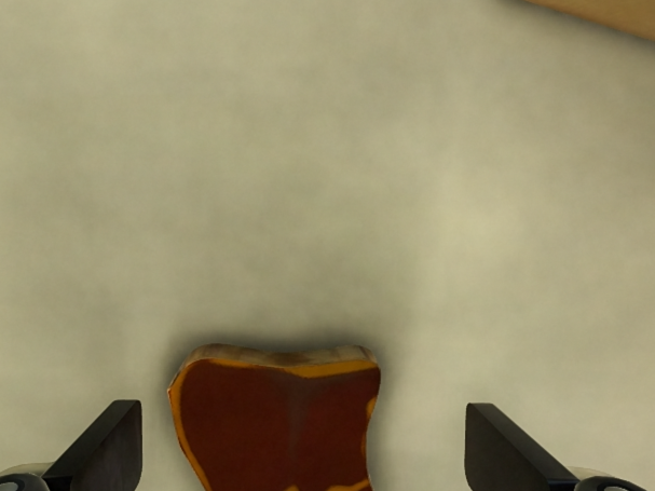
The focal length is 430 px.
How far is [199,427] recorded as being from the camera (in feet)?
0.425

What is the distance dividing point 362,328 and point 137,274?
0.241ft

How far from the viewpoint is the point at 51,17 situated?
0.374 ft

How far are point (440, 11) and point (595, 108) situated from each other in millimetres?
55

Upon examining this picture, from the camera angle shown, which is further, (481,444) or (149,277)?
(149,277)

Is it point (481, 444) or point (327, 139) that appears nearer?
point (481, 444)

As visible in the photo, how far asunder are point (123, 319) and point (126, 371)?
18 mm

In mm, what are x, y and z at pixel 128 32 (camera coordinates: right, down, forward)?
(-57, -61, 117)

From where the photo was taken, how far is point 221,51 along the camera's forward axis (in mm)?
121

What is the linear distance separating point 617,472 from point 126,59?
21.1 centimetres

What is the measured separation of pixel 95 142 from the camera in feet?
0.398

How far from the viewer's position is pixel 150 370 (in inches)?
5.36

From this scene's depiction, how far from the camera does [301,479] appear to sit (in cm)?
13.7

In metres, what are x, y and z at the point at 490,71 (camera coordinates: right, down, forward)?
(0.047, -0.051, 0.131)

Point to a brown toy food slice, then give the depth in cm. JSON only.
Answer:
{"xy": [312, 409], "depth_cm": 13.3}

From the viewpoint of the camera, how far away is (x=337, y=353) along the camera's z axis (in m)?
0.136

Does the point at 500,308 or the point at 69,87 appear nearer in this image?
the point at 69,87

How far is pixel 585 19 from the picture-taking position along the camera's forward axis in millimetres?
132
